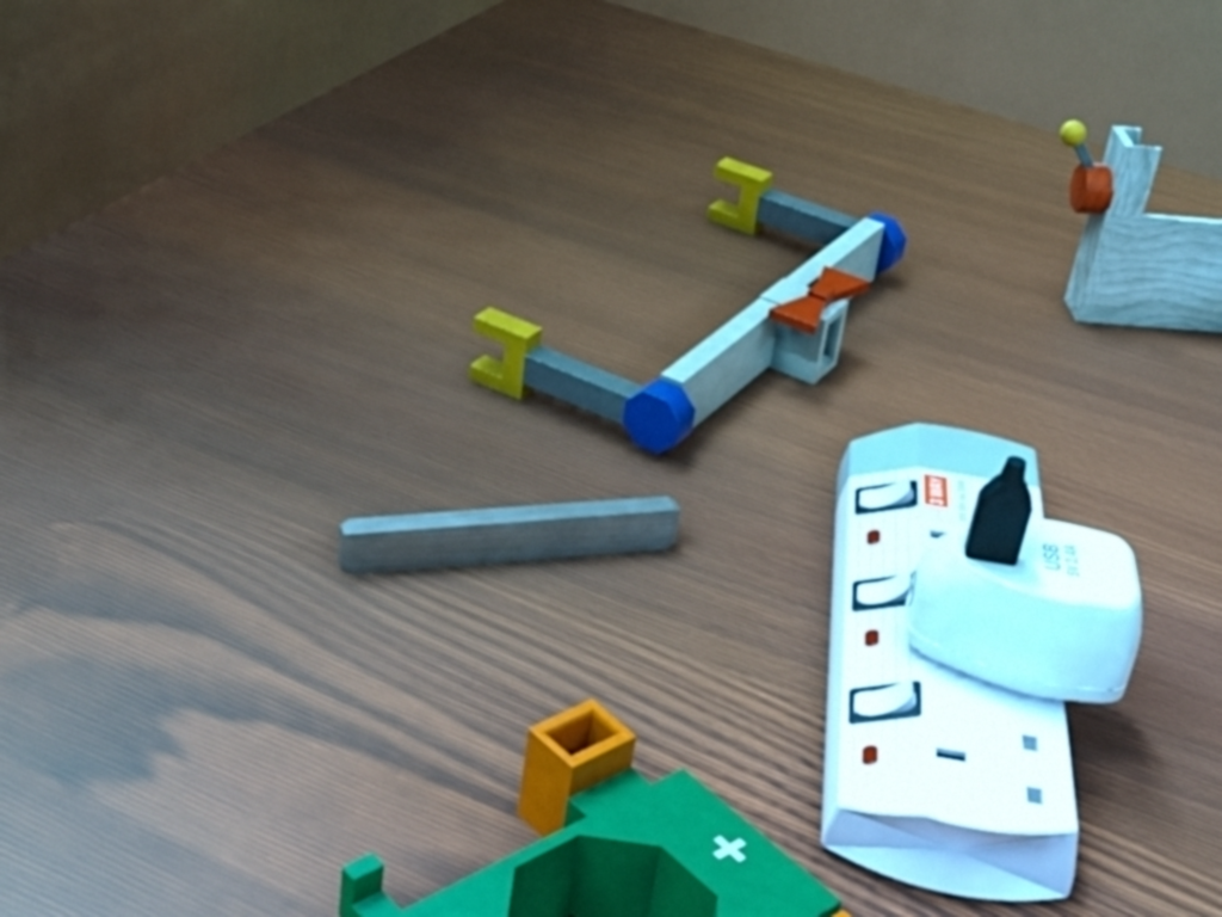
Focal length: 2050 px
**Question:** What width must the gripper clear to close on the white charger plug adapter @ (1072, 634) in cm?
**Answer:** about 6.6 cm

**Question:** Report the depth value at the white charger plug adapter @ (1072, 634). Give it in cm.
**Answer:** about 57.8 cm

